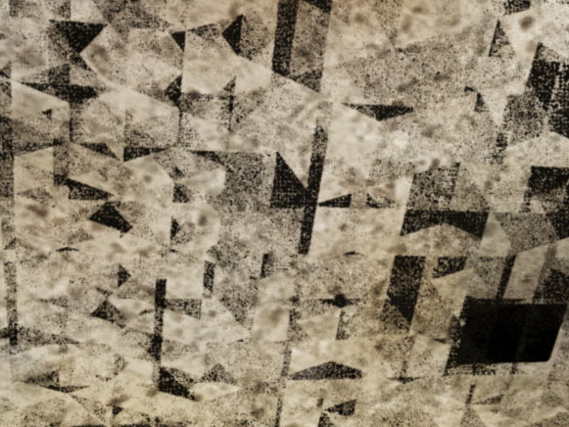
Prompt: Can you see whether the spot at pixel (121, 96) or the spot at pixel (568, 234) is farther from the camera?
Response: the spot at pixel (568, 234)

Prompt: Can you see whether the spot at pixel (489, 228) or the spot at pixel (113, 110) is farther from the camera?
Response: the spot at pixel (489, 228)

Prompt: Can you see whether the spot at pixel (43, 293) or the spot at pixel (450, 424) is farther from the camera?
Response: the spot at pixel (450, 424)

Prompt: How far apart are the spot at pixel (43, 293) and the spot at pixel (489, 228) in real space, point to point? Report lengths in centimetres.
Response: approximately 25.7 centimetres

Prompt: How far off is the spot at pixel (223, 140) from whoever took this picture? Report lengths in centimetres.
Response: approximately 36.1 centimetres

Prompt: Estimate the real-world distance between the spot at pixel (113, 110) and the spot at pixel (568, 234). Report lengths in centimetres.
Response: approximately 26.3 centimetres

